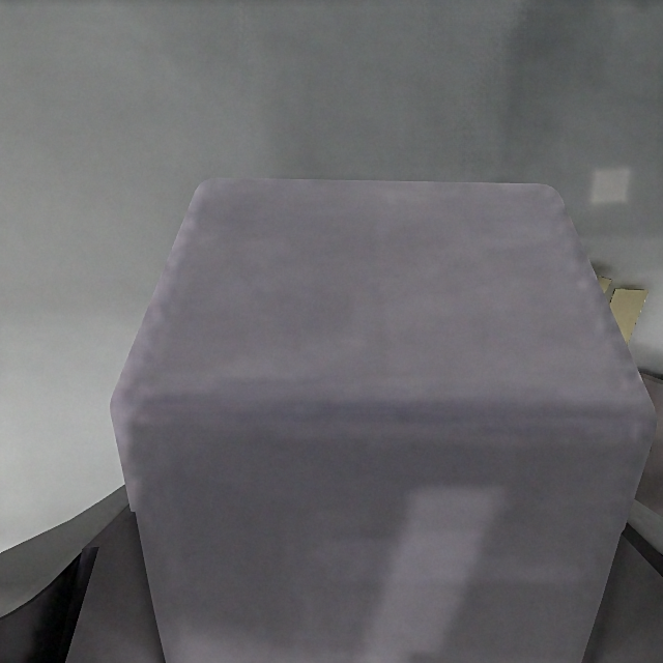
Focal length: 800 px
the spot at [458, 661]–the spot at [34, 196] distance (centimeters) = 18.8
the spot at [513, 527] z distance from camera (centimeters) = 10.7
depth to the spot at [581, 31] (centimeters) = 22.1
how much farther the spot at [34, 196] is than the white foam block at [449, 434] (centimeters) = 14.7
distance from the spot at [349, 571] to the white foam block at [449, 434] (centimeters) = 2.9
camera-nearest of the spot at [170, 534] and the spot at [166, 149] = spot at [170, 534]
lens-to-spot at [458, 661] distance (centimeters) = 12.5
